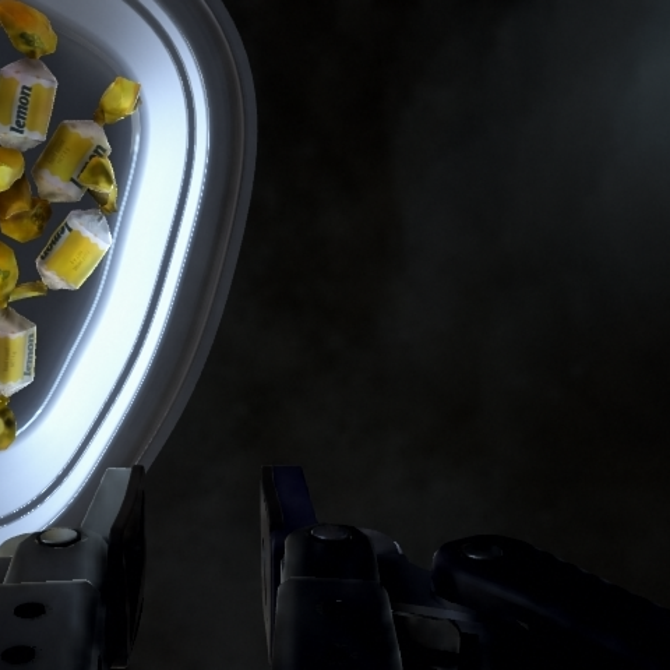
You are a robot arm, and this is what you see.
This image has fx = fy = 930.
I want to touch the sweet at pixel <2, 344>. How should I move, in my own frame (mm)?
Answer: Left: 58 millimetres, up: 17 millimetres and forward: 89 millimetres
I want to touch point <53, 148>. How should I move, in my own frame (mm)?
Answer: Left: 43 millimetres, up: 69 millimetres and forward: 93 millimetres
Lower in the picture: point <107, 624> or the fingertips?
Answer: Point <107, 624>
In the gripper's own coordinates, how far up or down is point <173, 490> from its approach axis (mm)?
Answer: Down: 35 millimetres
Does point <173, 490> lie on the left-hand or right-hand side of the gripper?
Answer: Left
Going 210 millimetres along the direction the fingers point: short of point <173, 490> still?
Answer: No
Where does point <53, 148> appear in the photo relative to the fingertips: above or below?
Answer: Above
